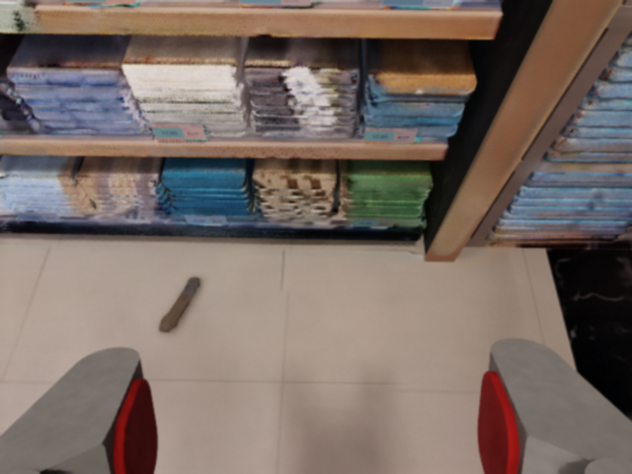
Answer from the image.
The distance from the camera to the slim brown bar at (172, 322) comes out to 40.2 inches.
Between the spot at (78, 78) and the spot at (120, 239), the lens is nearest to the spot at (78, 78).
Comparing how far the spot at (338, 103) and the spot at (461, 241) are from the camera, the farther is the spot at (461, 241).
